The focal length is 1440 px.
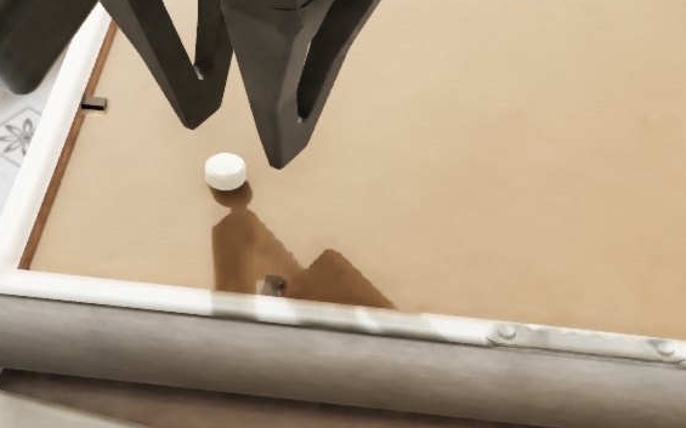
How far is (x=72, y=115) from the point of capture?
0.431 meters

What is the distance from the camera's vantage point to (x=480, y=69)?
0.467 meters

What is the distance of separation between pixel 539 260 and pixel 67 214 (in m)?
0.132

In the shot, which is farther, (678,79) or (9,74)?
(678,79)

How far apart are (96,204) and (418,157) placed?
0.096 meters

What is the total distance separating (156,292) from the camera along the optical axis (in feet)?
1.238

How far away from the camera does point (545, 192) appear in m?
0.423

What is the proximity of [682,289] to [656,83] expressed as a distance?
0.316ft

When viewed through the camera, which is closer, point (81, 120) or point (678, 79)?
point (81, 120)

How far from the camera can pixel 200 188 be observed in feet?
1.361

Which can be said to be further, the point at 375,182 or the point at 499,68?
the point at 499,68

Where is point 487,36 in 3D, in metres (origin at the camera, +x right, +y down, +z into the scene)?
(0.048, -0.059, 0.481)

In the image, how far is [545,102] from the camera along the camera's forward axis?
45.6cm

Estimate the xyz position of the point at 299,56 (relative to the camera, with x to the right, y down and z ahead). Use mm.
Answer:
(-10, -38, 346)

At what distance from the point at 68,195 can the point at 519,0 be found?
17.9 centimetres

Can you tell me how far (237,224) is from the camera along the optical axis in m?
0.404

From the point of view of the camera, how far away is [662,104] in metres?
0.459
